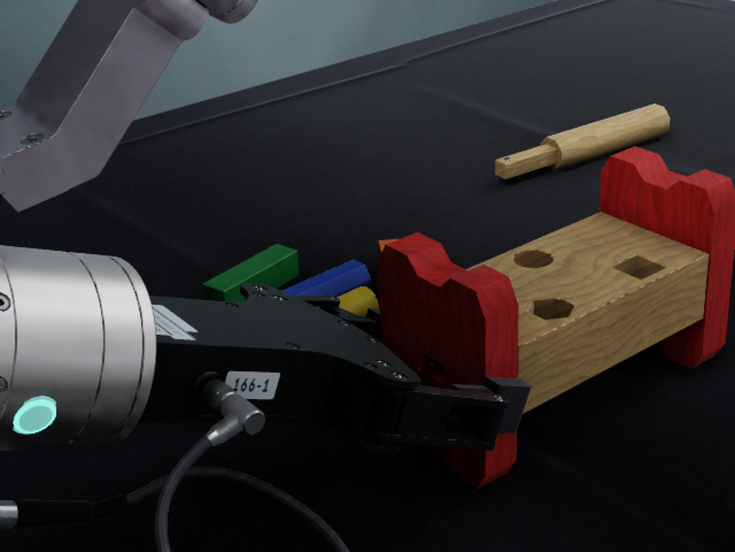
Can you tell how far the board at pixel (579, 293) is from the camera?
Approximately 47 cm
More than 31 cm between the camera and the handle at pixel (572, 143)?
Yes
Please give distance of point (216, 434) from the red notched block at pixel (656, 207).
Approximately 24 cm
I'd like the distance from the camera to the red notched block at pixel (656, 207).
Approximately 51 cm
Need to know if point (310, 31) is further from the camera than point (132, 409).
Yes
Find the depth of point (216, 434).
Approximately 34 cm
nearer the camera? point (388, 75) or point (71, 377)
Point (71, 377)
